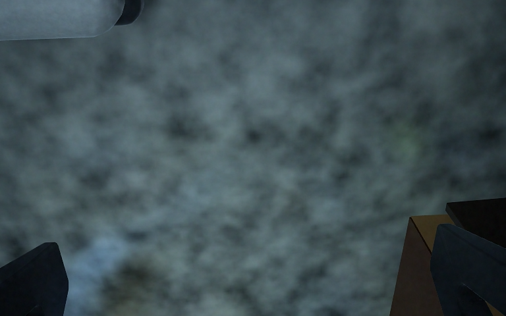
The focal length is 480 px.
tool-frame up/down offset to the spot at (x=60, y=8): 2.5 centimetres down
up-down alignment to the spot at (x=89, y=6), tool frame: 2.4 centimetres down
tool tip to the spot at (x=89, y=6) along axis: 38.6 centimetres
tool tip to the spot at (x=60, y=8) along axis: 38.3 centimetres
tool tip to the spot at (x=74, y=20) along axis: 38.6 centimetres
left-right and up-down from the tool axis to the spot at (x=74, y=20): 15.7 centimetres left and 3.7 centimetres down
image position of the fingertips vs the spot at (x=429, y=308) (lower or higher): higher
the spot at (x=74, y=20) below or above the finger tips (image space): above
